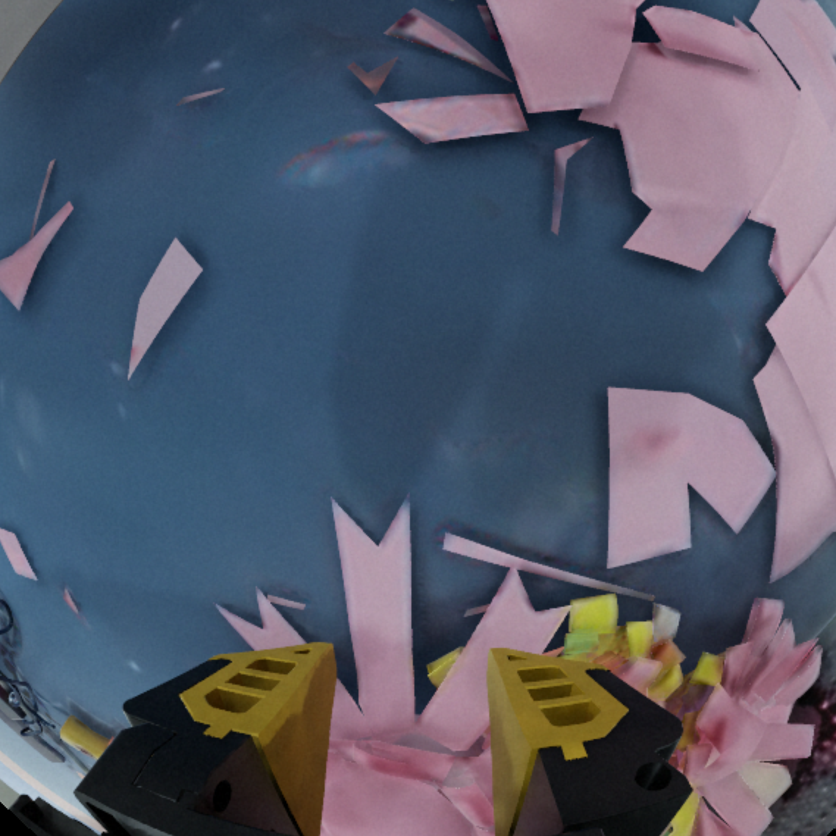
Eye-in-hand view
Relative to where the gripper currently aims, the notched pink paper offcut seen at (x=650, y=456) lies 0.079 meters to the right and 0.059 meters up.
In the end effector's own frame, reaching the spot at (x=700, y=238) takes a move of 0.093 meters to the right, 0.130 meters up and 0.010 meters forward.
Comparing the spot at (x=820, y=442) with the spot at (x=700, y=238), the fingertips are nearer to the spot at (x=700, y=238).
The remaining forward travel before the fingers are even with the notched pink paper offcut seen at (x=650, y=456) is 0.023 meters.
